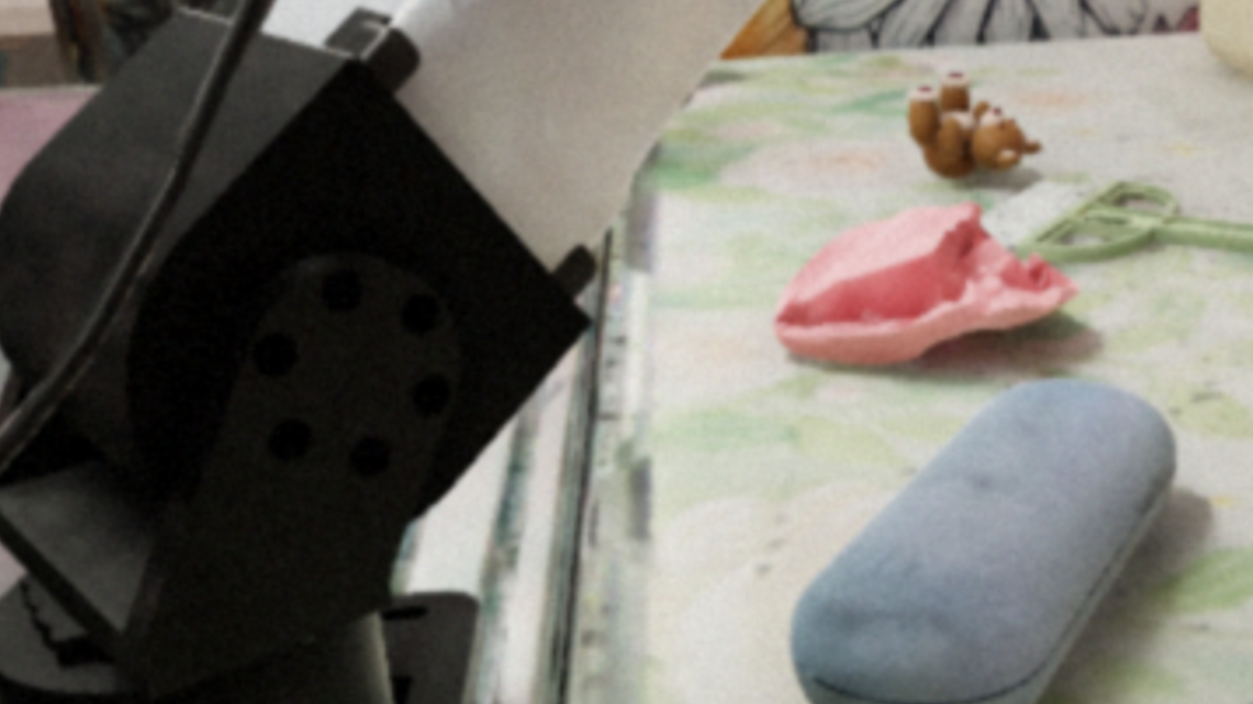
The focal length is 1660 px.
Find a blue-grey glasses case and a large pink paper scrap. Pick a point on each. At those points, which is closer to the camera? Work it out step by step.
Blue-grey glasses case: pixel (974, 565), depth ~ 38.4 cm
Large pink paper scrap: pixel (957, 285), depth ~ 60.6 cm
Depths: 38.4 < 60.6
Answer: blue-grey glasses case
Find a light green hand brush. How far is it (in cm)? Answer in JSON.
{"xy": [1048, 211], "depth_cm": 75.4}
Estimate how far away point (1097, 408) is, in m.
0.465
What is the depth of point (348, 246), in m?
0.251
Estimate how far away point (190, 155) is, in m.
0.198
